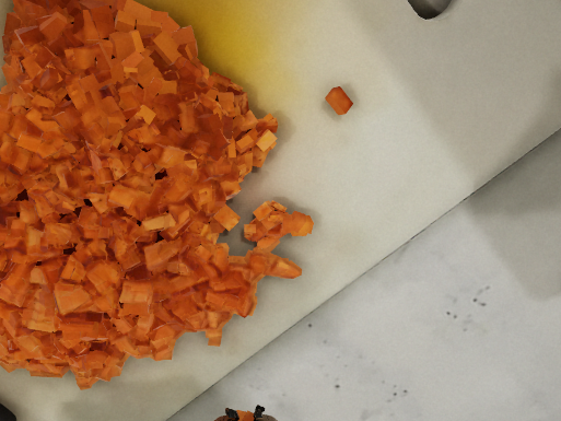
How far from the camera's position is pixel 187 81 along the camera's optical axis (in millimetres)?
207

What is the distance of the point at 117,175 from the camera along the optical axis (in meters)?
0.20

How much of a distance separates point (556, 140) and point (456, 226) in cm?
6.7

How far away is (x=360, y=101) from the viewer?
0.742 ft

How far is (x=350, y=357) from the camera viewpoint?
0.31 meters

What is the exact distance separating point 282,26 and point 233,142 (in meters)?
0.06

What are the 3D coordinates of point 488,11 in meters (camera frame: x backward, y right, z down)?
(-0.213, 0.092, -0.088)

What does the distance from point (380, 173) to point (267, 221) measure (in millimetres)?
63

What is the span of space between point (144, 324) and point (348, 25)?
178 millimetres

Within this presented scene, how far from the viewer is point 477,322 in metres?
0.30

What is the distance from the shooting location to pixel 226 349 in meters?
0.28

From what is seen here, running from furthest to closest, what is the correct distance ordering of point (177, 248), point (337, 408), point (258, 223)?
point (337, 408) > point (258, 223) > point (177, 248)

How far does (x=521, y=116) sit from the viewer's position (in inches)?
9.19

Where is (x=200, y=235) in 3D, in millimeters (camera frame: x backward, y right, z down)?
(-234, -41, 13)

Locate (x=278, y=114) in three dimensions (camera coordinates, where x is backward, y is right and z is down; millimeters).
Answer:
(-226, -1, -47)

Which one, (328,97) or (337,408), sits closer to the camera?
(328,97)

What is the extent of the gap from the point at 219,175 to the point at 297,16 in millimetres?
79

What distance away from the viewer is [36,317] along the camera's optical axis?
22.3 cm

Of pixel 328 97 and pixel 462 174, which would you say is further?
pixel 462 174

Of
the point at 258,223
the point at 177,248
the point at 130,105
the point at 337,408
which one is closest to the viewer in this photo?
the point at 130,105

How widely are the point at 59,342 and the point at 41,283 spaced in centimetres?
4.4

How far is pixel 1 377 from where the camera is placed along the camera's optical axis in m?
0.29

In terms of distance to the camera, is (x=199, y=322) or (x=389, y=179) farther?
(x=199, y=322)
